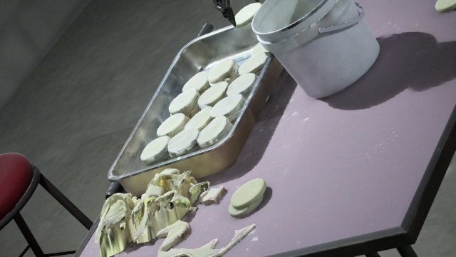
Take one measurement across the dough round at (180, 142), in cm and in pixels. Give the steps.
Physical span ≈ 7.3 cm
Opposite edges: (168, 151), (199, 131)
Span in the image = sqrt((199 - 168)^2 + (151 - 131)^2) = 37 px
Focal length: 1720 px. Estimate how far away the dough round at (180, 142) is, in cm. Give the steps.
Distance = focal length * physical span / span in the image = 1720 * 7.3 / 37 = 339.4 cm
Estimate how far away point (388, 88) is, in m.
3.207
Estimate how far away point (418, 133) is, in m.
3.007
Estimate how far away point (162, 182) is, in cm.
331.6
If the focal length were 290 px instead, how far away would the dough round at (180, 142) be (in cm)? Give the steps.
Distance = focal length * physical span / span in the image = 290 * 7.3 / 37 = 57.2 cm
